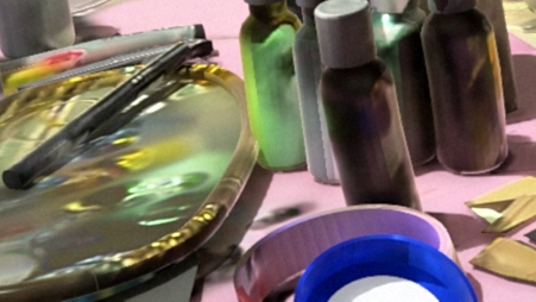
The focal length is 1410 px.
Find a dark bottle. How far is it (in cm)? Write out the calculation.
Location: (461, 109)
Edge pixels: (430, 87), (500, 77)
Span in the image = √((500 − 430)² + (87 − 77)²) = 71 px
Actual span ≈ 2.9 cm
Distance = focal length × actual span ÷ span in the image = 1410 × 2.9 ÷ 71 = 57.6 cm
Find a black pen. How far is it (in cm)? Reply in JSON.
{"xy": [29, 165], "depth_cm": 59.3}
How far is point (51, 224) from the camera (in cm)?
55.4
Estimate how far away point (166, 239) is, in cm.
51.3
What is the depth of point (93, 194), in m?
0.577
